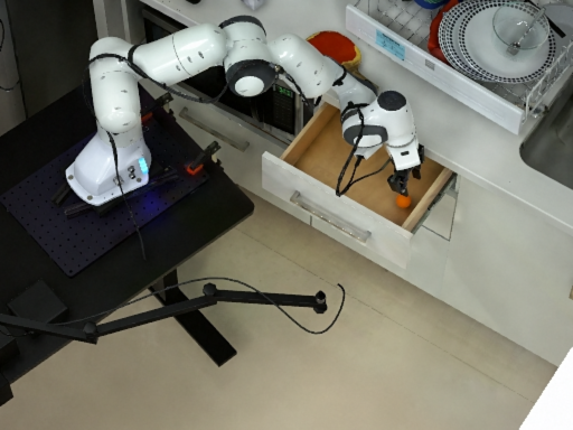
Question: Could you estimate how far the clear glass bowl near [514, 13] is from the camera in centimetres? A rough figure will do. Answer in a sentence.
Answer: The depth of the clear glass bowl near [514, 13] is 448 centimetres.

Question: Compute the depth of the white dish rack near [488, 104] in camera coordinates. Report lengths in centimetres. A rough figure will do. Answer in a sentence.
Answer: The white dish rack near [488, 104] lies at roughly 436 centimetres from the camera.

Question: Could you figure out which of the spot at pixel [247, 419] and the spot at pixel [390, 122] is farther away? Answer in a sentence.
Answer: Measured from the camera, the farther of the spot at pixel [247, 419] and the spot at pixel [390, 122] is the spot at pixel [247, 419].

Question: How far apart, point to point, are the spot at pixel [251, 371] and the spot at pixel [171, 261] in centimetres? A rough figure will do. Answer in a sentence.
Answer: Measured point to point, the spot at pixel [251, 371] and the spot at pixel [171, 261] are 88 centimetres apart.

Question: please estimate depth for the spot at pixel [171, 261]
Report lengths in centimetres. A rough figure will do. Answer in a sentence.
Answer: The range from the camera to the spot at pixel [171, 261] is 424 centimetres.

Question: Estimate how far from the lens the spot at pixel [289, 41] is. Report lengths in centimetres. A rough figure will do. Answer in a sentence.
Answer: The camera is separated from the spot at pixel [289, 41] by 397 centimetres.

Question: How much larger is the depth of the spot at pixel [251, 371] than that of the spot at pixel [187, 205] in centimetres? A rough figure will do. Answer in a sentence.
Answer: The difference in camera distance, the spot at pixel [251, 371] minus the spot at pixel [187, 205], is 70 centimetres.

